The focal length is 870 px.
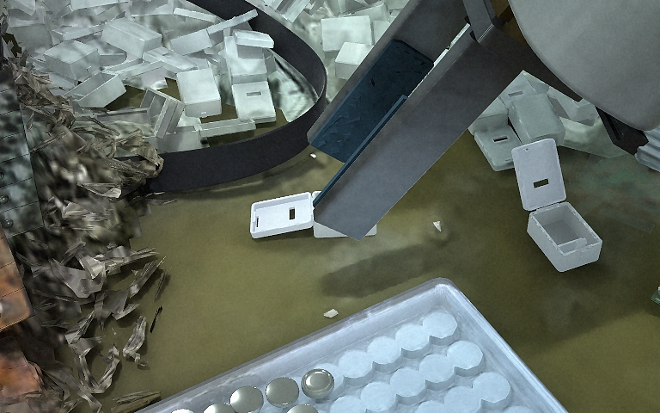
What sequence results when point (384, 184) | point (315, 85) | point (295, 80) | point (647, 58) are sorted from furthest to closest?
1. point (295, 80)
2. point (315, 85)
3. point (384, 184)
4. point (647, 58)

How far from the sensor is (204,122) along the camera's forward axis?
16.88 inches

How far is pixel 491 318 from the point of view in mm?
332

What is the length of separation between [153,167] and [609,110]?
23.2cm

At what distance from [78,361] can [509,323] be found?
0.160m

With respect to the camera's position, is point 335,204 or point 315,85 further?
point 315,85

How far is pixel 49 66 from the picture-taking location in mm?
456

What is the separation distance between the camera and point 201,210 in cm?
38.3

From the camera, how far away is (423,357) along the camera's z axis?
0.309 m

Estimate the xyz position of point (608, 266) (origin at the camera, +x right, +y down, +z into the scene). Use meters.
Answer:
(0.112, 0.024, 0.349)

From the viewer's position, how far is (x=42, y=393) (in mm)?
302

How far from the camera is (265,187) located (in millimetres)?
392

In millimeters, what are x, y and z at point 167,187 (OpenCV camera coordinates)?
(-73, -9, 388)

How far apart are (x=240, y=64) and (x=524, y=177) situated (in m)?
0.155

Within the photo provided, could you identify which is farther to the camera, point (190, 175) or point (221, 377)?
point (190, 175)

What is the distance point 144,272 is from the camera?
0.349 meters

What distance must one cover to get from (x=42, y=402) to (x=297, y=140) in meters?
0.157
